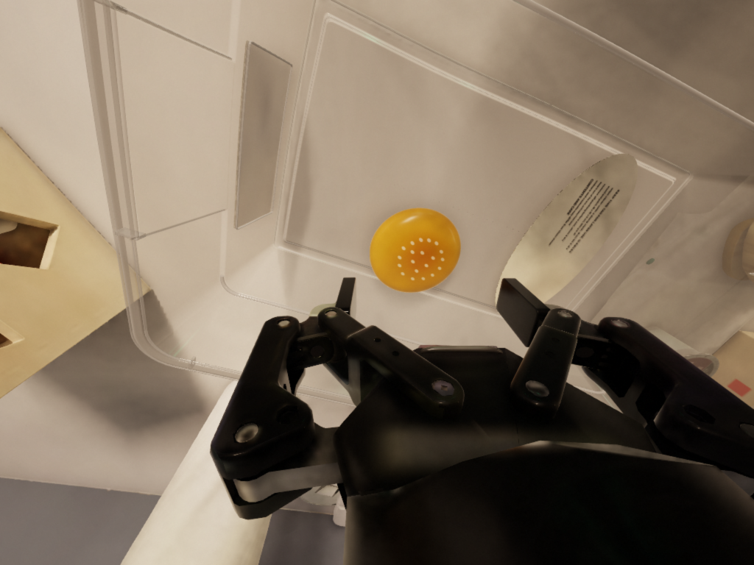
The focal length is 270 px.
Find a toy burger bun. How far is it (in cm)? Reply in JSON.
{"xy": [414, 256], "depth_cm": 20.2}
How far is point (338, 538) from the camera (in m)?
0.45
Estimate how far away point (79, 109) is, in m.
0.17
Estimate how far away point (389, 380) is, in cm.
8.1
